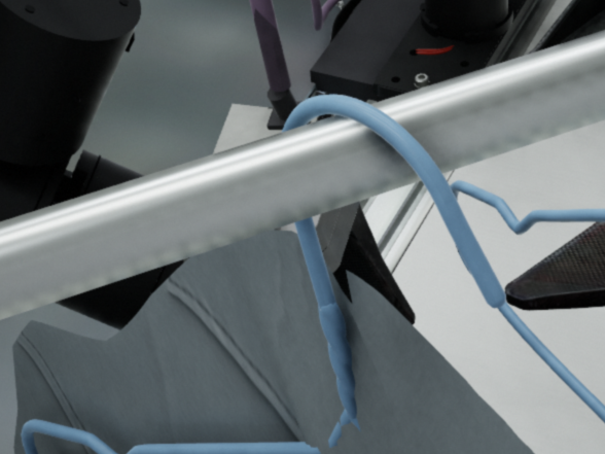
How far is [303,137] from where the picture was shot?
33.8cm

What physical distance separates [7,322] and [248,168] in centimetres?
75.6

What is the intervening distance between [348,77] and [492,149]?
0.862 m

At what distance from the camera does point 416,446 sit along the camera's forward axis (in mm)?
384

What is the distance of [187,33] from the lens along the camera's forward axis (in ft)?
4.202

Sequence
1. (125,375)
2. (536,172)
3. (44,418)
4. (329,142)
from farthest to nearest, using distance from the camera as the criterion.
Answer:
1. (536,172)
2. (44,418)
3. (125,375)
4. (329,142)

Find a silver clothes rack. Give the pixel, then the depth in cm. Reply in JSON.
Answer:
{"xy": [191, 215], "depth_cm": 33.0}

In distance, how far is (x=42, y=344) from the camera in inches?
22.22

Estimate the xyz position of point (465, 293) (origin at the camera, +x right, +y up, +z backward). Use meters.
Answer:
(0.105, -0.043, -1.049)

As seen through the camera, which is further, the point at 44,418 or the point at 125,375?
the point at 44,418

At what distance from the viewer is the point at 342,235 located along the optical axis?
53.3 centimetres

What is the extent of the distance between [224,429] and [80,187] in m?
0.152

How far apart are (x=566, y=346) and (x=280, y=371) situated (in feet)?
1.967

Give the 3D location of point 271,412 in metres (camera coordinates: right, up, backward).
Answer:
(-0.009, -0.052, -0.456)

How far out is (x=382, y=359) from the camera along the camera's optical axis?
1.264ft

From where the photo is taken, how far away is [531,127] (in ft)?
1.137

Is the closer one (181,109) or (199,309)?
(199,309)

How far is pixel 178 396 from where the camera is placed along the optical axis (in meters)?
0.497
